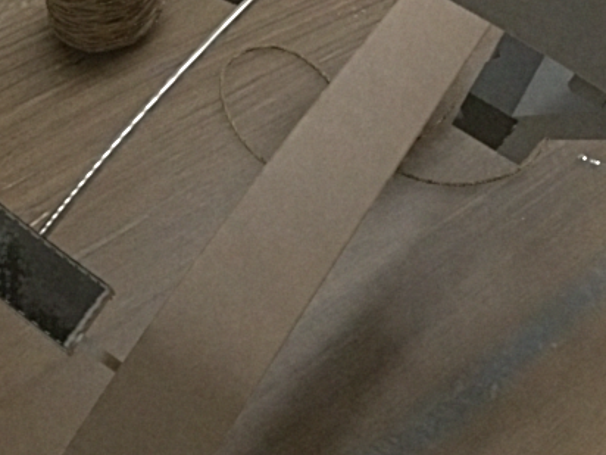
Need the closer of the spot at pixel (x=489, y=365) and the spot at pixel (x=171, y=342) to the camera. Answer in a sentence.
=> That would be the spot at pixel (x=171, y=342).
Compared with the light brown bar at (x=227, y=327), is the spot at pixel (x=291, y=445) closer to the camera? Write 1 for yes and 0 for no.
=> 0
Work out how far the spot at pixel (x=340, y=105) is from the camera's viewpoint. [cm] Tell me briefly.
=> Maybe 17.4 cm.
Depth estimate for the spot at pixel (x=158, y=59), please. [cm] Tell me briefly.
=> Roughly 37.2 cm.
Give the depth of the spot at pixel (x=378, y=452) relative to the camera. [cm] Tell me briefly.
=> 28.9 cm, roughly.
